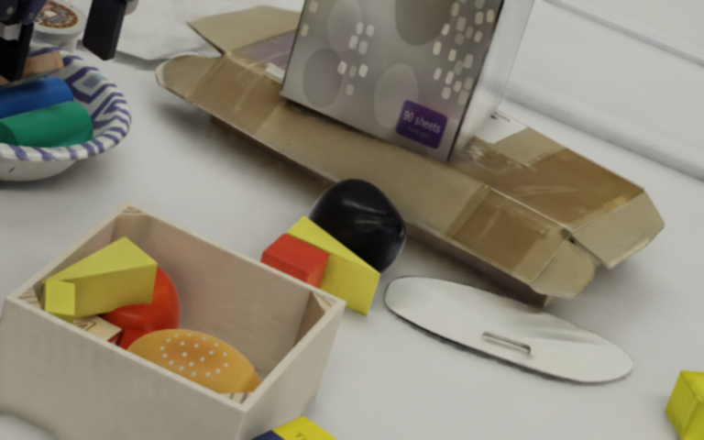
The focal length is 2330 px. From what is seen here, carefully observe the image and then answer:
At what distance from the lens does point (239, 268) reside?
1215 mm

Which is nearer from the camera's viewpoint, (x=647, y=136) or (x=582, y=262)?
(x=582, y=262)

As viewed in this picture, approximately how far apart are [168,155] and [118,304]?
0.252m

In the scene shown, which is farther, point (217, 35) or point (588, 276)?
point (217, 35)

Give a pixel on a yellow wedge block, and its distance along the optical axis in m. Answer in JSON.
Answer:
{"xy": [118, 272], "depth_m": 1.162}

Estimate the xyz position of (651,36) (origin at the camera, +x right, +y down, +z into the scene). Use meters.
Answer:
(0.226, -0.139, 1.762)

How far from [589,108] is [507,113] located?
0.061 meters

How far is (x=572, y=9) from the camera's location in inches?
69.78

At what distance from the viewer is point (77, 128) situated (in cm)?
134.6

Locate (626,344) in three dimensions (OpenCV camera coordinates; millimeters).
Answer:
(162, 73, 1371)

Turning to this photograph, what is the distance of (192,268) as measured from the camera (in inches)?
48.27

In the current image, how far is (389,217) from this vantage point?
1328 millimetres

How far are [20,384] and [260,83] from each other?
353 mm

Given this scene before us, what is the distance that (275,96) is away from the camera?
142.3cm

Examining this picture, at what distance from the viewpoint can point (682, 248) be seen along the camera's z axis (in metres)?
1.497

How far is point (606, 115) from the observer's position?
1.616 m

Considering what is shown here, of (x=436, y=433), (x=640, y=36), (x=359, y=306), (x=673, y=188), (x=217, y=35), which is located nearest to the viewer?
(x=436, y=433)

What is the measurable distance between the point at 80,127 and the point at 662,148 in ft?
1.460
